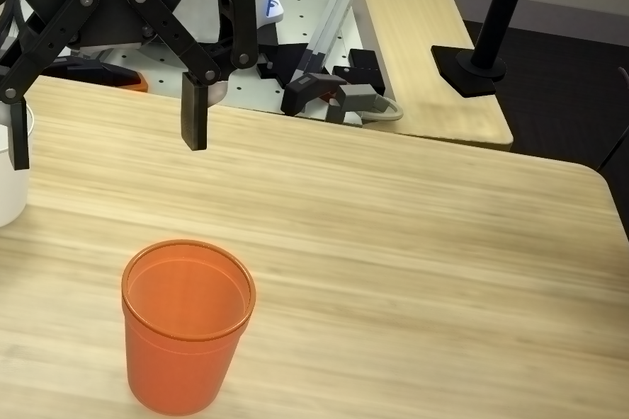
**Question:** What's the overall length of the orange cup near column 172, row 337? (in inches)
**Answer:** 4.1

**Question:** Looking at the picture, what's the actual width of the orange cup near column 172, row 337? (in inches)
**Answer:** 2.7

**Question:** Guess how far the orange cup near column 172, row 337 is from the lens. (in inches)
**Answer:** 19.0

